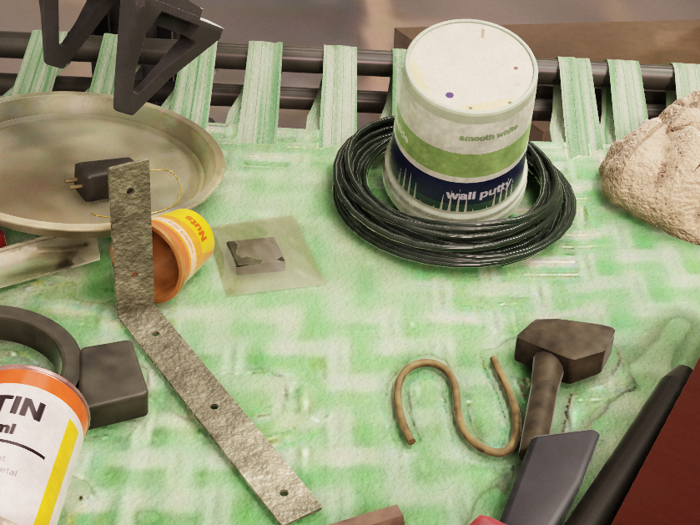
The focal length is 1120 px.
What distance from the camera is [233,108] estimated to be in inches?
39.02

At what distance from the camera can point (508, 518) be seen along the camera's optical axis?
592 millimetres

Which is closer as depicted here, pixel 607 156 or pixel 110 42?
pixel 607 156

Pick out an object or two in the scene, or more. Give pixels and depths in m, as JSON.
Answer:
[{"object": "small translucent packet", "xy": [285, 259], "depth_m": 0.802}, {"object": "black wire coil", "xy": [469, 253], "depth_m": 0.801}, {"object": "hammer", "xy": [572, 356], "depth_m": 0.695}, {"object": "dark grey ring clamp", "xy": [89, 372], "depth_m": 0.680}]

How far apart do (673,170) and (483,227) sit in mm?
162

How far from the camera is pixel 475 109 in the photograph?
2.492ft

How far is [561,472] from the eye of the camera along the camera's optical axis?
61.8cm

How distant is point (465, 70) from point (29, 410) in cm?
38.0

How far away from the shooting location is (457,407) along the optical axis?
687mm

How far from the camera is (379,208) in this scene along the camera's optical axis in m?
0.82

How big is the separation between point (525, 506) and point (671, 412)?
10.4 cm

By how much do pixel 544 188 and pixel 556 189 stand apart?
0.01 meters

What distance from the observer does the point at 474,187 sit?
2.670ft

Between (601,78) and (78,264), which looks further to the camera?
(601,78)

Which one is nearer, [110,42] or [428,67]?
[428,67]

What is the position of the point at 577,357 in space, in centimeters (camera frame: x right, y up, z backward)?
(14.3, -6.0, -69.5)

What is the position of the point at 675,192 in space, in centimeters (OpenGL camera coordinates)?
(24.6, 5.3, -83.5)

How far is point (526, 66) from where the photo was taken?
0.79m
